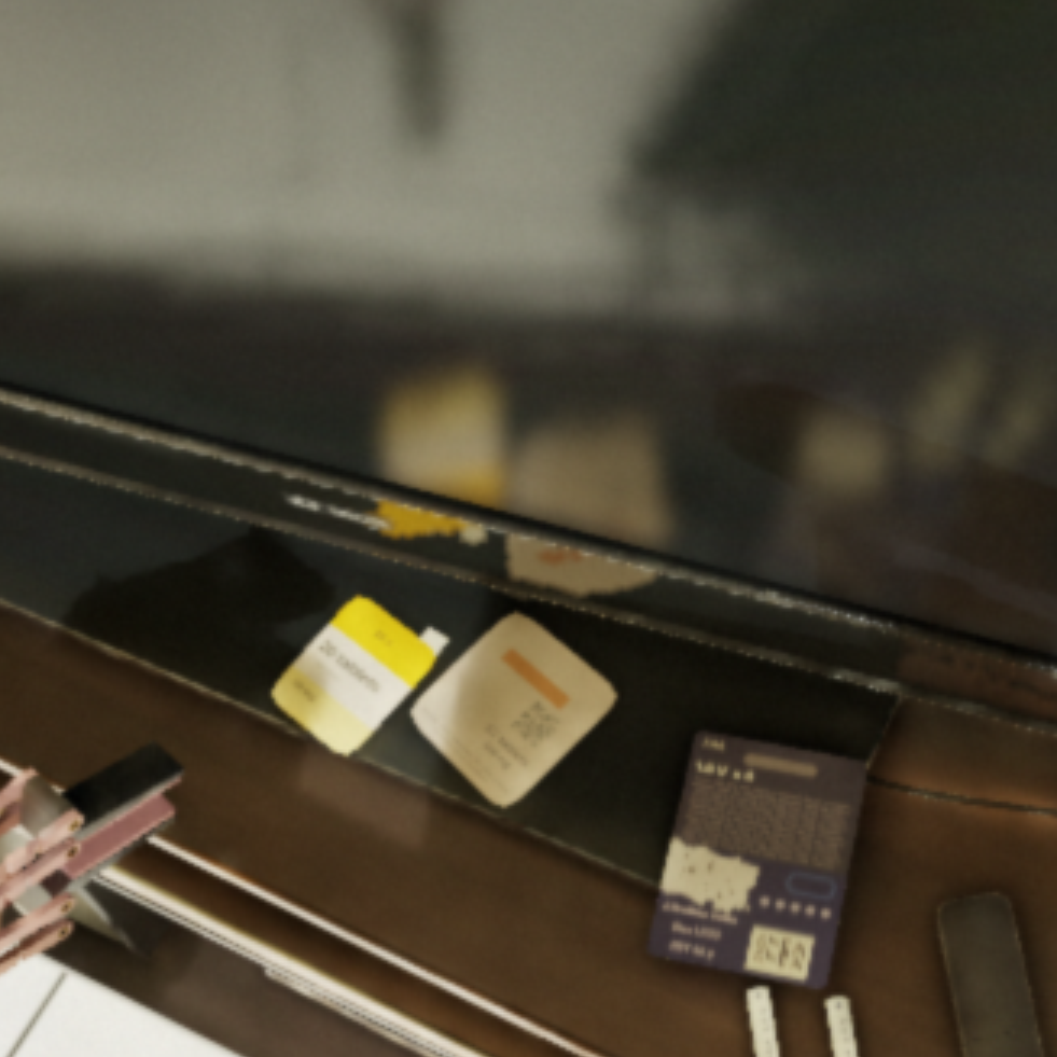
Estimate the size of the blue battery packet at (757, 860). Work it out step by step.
Real size: about 11.4 cm
Edge pixels: (735, 972), (780, 746)
Apparent size = sqrt((780 - 735)^2 + (972 - 746)^2) = 230 px
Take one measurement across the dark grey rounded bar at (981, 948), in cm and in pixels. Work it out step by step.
Real size: about 6.7 cm
Edge pixels: (971, 895), (999, 1034)
Apparent size = sqrt((999 - 971)^2 + (1034 - 895)^2) = 142 px
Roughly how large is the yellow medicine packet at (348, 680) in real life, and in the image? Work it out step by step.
Real size: about 7.0 cm
Edge pixels: (306, 727), (399, 624)
Apparent size = sqrt((399 - 306)^2 + (727 - 624)^2) = 139 px
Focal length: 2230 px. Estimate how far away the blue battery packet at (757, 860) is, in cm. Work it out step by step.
Depth = focal length * real size / apparent size = 2230 * 11.4 / 230 = 110.5 cm
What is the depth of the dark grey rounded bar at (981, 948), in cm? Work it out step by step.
Depth = focal length * real size / apparent size = 2230 * 6.7 / 142 = 105.2 cm
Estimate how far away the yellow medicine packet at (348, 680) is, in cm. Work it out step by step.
Depth = focal length * real size / apparent size = 2230 * 7.0 / 139 = 112.3 cm
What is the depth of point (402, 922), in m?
1.085
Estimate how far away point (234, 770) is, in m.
1.125
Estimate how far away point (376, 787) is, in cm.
111.7
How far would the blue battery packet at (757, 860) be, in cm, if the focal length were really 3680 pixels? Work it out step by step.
Depth = focal length * real size / apparent size = 3680 * 11.4 / 230 = 182.4 cm
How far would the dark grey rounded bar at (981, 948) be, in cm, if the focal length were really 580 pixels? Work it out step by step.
Depth = focal length * real size / apparent size = 580 * 6.7 / 142 = 27.4 cm
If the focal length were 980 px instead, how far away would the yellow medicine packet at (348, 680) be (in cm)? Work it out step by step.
Depth = focal length * real size / apparent size = 980 * 7.0 / 139 = 49.4 cm
